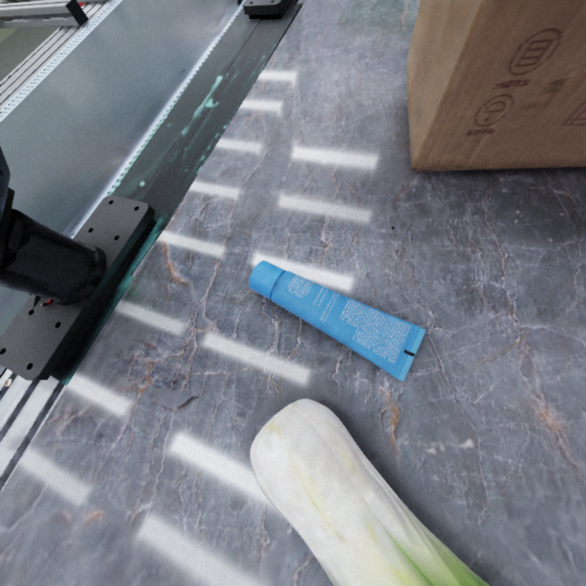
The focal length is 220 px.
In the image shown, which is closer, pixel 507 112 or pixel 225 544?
pixel 225 544

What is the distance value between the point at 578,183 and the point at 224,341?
0.35 meters

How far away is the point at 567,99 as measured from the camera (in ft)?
0.52

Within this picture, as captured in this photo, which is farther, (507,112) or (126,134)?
(126,134)

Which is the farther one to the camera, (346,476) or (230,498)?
(230,498)

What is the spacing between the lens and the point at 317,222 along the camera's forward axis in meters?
0.22

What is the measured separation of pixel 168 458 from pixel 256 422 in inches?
2.97

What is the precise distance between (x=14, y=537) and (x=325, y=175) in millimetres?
415

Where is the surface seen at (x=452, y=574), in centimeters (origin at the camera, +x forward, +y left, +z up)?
(10.1, -7.5, -13.2)

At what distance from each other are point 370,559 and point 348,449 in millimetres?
41

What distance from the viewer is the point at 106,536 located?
15.8 centimetres

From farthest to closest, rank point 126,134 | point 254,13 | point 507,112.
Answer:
1. point 254,13
2. point 126,134
3. point 507,112

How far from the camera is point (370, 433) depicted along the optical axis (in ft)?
0.51

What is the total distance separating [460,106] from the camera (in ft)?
0.55

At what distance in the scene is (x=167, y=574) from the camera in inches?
5.75

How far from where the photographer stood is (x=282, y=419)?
125 mm

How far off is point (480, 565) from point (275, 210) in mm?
304

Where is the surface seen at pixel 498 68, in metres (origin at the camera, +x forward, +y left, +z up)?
(0.146, -0.139, 0.152)

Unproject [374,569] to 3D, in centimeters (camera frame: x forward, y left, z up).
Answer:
(9.5, -3.6, -12.2)

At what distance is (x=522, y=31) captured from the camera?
13.0cm

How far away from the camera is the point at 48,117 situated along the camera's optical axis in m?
0.38

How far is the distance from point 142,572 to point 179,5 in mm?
867

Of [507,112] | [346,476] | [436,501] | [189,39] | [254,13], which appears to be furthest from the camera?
[189,39]
